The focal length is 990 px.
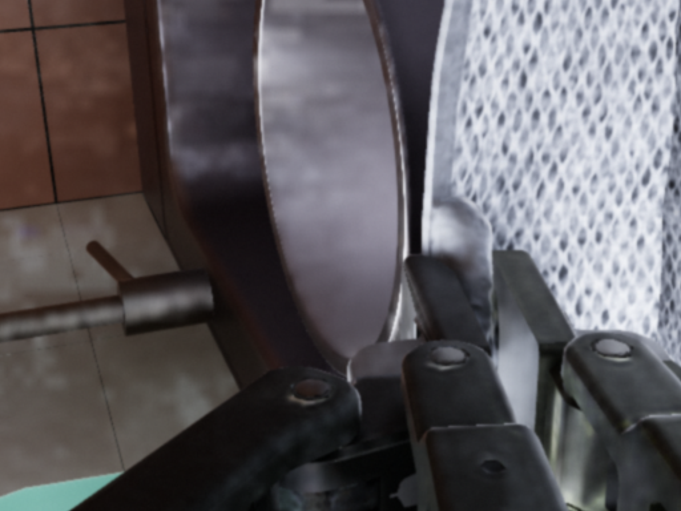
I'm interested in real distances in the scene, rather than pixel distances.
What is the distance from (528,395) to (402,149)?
26.4 centimetres

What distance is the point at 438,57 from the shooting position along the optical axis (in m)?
0.153

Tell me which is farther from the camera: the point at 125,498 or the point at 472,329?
the point at 472,329

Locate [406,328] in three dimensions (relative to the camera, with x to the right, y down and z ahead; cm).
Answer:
(1.1, 1.2, 16.5)

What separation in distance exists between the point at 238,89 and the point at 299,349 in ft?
1.057

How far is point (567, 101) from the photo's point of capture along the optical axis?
6.62 inches

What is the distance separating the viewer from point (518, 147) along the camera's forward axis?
0.549 ft

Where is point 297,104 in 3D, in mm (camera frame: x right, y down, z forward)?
(-27, -93, 613)

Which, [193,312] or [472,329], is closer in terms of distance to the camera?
[472,329]

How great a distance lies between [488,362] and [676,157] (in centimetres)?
10.3

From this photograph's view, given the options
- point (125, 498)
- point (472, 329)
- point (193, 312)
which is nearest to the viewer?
point (125, 498)

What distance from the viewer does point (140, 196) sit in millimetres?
1102

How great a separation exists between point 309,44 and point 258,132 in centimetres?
6.5

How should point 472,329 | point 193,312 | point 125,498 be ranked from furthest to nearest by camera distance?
point 193,312, point 472,329, point 125,498

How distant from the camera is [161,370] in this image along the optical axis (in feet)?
2.460

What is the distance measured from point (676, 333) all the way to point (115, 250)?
800 millimetres

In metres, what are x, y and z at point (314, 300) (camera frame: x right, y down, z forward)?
(-0.015, 0.026, 0.584)

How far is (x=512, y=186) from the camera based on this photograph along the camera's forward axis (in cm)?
17.0

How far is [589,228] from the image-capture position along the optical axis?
0.179 meters

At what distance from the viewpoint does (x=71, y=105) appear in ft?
3.446

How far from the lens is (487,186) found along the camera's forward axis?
167 millimetres

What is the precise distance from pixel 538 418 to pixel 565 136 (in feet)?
0.178
